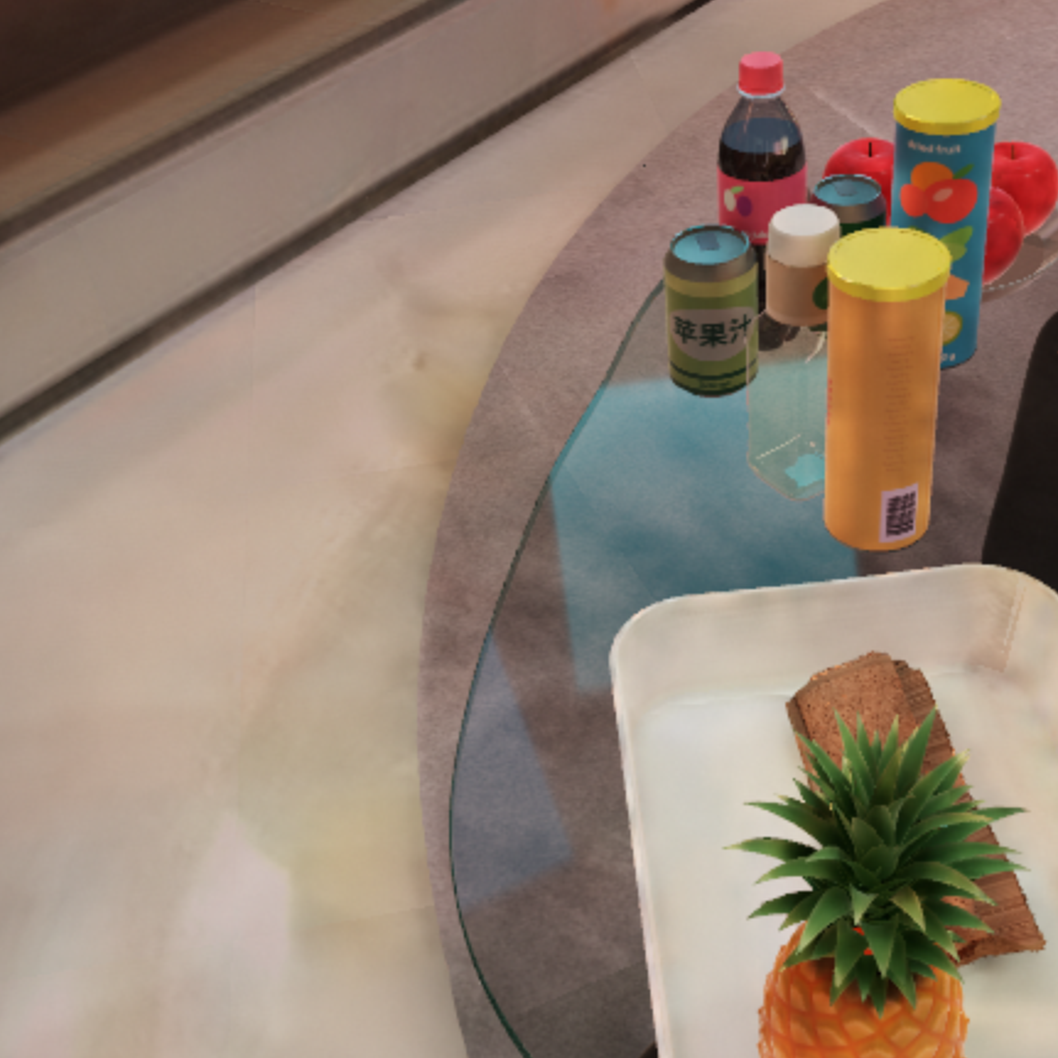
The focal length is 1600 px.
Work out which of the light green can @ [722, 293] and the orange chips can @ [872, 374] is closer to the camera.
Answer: the orange chips can
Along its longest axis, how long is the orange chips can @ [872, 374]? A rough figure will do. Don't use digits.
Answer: twenty-one centimetres
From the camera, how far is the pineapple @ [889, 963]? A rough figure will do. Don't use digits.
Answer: sixty-one centimetres
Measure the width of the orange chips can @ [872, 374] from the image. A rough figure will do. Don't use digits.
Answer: seven centimetres
